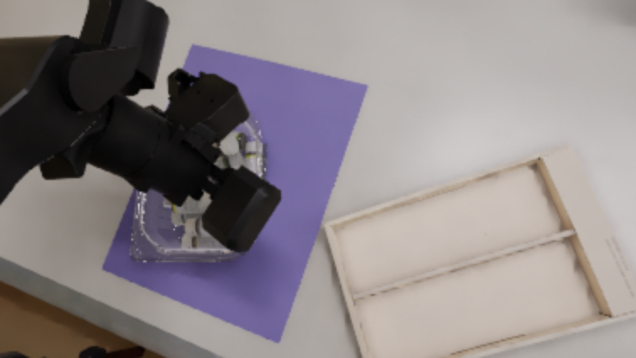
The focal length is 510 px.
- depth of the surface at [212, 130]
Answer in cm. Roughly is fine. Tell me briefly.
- Roughly 42 centimeters.
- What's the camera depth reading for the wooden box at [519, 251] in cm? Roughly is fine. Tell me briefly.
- Roughly 54 centimeters.
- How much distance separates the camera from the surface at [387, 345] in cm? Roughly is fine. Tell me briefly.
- The depth is 57 centimeters.
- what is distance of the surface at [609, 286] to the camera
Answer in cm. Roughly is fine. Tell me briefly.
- Estimated at 51 centimeters.
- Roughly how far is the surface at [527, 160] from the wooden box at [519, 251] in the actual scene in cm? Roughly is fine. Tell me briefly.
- Estimated: 10 centimeters.
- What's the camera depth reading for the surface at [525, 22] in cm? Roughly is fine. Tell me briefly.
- Its depth is about 61 centimeters.
